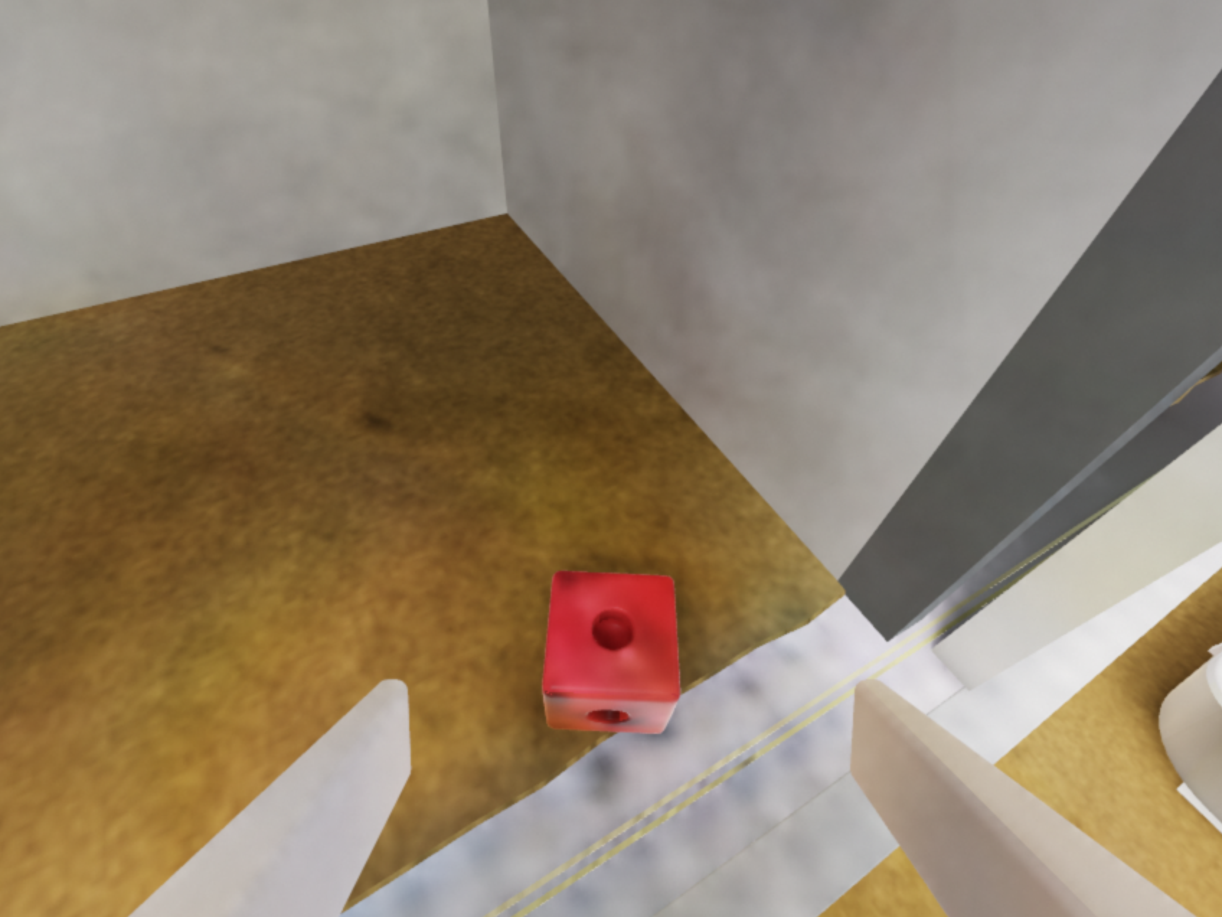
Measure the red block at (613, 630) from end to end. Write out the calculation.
Physical size ≈ 4.4 cm
Edge pixels: (609, 730), (616, 572)
Size in the image = √((616 - 609)² + (730 - 572)²) = 158 px
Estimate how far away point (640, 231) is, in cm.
22.5
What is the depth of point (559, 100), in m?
0.244
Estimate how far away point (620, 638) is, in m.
0.151
